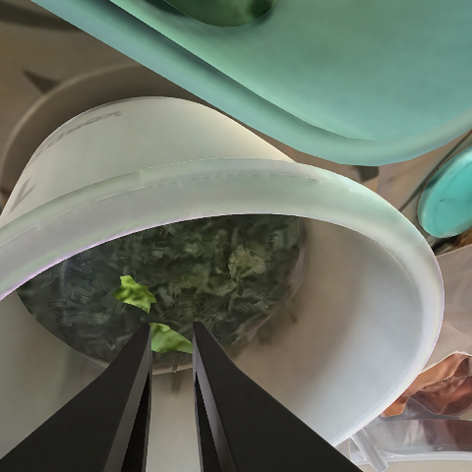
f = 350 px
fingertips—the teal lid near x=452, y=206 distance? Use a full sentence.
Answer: The gap between the jaw tips and the teal lid near x=452, y=206 is about 20.4cm.
